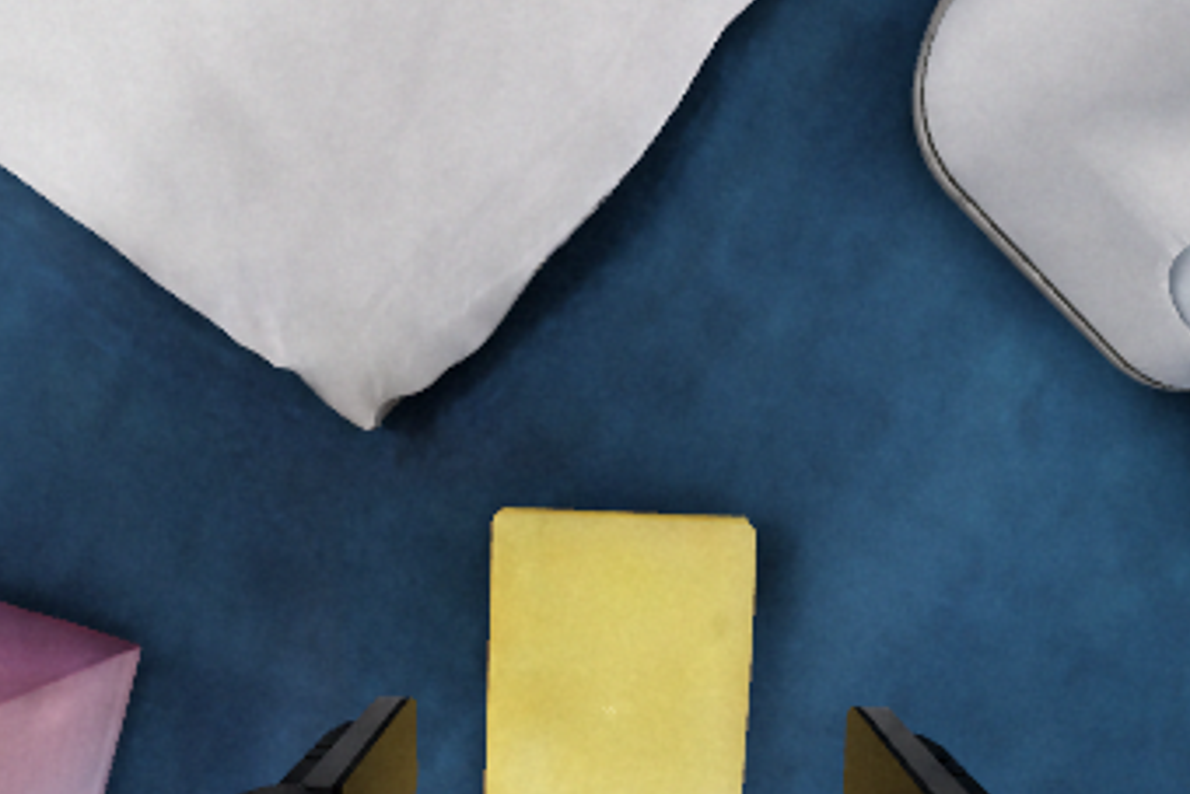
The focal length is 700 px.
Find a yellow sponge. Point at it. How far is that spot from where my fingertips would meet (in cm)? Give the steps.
Where the fingertips would meet: at (628, 737), depth ≈ 14.6 cm
Yellow sponge: at (656, 771), depth ≈ 18.1 cm
Ahead = object depth − fingertip depth = 18.1 − 14.6 = 3.5 cm
Right of the fingertips ≈ 0.9 cm
Down from the fingertips ≈ 2.2 cm
Straight-line distance = √(ahead² + right² + down²) = √(3.5² + 0.9² + 2.2²) = 4.2 cm
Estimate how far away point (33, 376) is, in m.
0.206
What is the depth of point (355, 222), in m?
0.179
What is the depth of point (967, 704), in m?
0.206
